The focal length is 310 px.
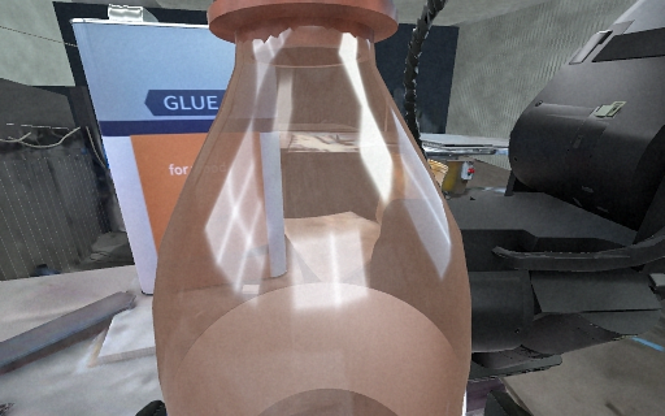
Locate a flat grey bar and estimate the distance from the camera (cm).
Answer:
[27, 346], 29.9 cm

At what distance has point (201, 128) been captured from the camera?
1.042 ft

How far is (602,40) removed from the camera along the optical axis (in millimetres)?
141

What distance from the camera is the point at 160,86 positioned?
29.5 centimetres

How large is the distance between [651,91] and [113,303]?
0.461 metres

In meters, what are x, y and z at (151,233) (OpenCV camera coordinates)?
(-0.203, 0.028, 0.342)

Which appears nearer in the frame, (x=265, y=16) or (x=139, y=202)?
(x=265, y=16)

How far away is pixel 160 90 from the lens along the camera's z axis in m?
0.297

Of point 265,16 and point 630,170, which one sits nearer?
point 265,16

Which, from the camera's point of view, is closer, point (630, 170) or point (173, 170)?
point (630, 170)

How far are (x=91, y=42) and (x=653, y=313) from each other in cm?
42.8

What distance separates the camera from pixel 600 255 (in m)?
0.111

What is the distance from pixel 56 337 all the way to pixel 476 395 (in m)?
0.399

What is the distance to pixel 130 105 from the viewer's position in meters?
0.295

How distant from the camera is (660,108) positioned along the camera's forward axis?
10.3cm

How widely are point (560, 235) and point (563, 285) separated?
1.09 inches

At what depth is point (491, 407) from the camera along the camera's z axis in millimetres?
86

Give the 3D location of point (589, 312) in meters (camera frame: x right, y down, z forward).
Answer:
(0.111, 0.045, 0.132)
